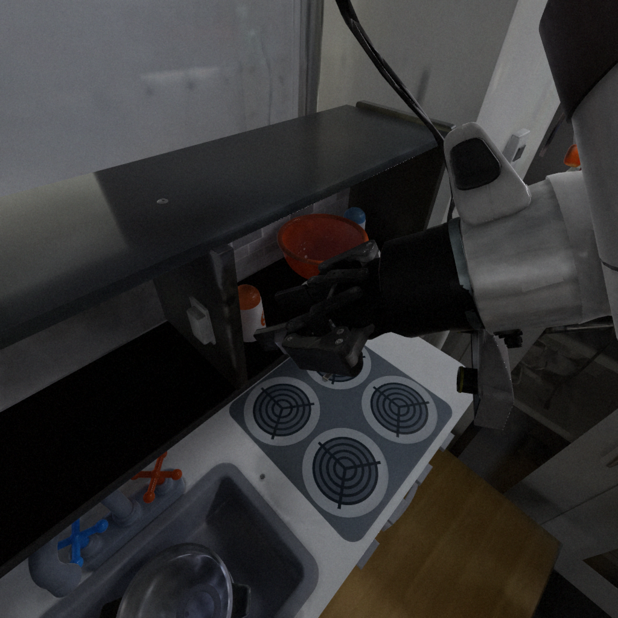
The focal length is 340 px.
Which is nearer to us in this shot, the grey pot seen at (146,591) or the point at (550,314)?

point at (550,314)

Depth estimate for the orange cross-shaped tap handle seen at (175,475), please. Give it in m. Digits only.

0.394

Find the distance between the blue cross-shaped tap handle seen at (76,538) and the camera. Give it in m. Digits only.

0.348

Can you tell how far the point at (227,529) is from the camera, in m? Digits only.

0.470

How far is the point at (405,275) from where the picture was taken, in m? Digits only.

0.215

